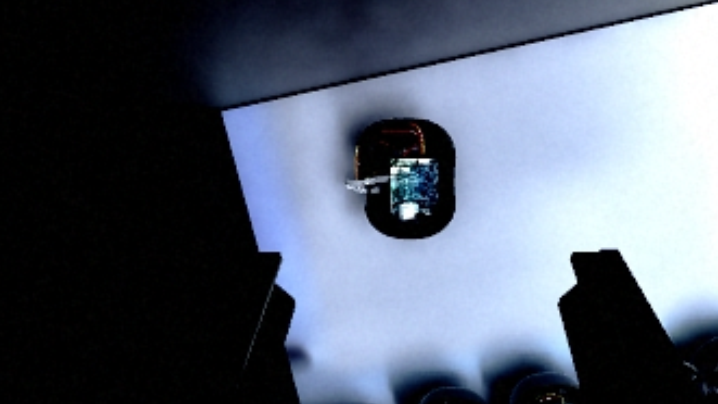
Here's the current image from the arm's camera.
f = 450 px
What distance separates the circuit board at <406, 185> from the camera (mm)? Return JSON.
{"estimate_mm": 345}
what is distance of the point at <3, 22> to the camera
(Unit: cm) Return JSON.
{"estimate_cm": 15.6}
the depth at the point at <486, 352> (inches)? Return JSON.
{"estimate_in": 15.1}
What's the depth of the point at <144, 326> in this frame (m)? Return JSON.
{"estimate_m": 0.265}
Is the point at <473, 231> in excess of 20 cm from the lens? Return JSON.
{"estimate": true}
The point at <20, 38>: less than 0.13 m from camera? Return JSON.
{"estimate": false}
